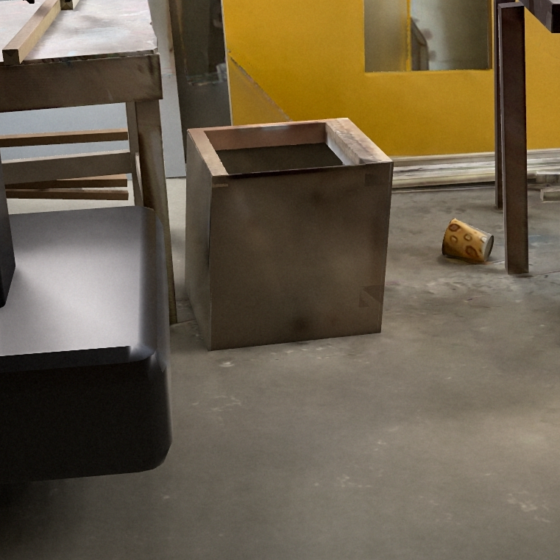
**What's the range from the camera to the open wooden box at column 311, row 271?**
2.09 meters

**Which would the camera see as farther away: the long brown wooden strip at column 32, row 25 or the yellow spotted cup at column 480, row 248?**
the yellow spotted cup

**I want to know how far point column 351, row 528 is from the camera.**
1.59 meters

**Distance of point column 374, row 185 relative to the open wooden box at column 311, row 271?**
0.18 meters

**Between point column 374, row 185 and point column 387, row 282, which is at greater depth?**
point column 387, row 282

